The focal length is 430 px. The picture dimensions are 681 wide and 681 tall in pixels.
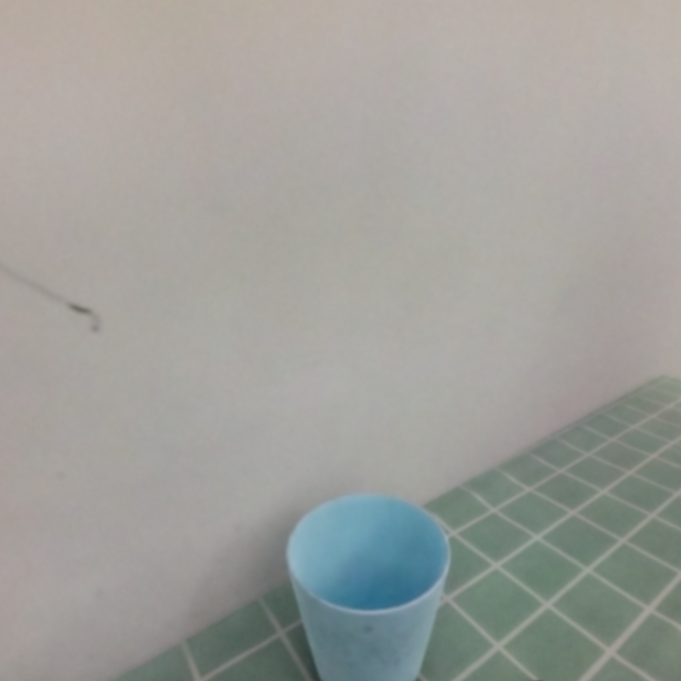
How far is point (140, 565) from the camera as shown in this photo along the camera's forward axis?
205mm

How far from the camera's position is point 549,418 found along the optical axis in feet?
1.40

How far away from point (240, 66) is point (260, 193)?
4.5cm

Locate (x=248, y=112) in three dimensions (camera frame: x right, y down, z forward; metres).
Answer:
(-0.036, -0.089, 0.197)

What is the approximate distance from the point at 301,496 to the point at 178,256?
0.15m

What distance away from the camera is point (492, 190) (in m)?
0.29

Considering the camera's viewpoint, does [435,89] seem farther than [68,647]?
Yes

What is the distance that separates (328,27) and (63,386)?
0.18 metres

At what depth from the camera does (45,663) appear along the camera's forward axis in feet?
0.61

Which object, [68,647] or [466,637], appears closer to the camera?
[68,647]

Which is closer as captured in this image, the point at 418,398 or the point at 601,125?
the point at 418,398

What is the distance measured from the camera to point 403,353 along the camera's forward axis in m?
0.28

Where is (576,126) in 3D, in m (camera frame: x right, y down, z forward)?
(0.173, -0.149, 0.333)

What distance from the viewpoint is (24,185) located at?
6.29 inches

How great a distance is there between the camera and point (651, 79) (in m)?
0.38

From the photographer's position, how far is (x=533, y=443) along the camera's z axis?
421 mm

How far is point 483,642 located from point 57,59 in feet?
1.02

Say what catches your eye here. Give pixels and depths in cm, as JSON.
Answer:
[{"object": "blue cup", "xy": [402, 554], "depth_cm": 21.8}]
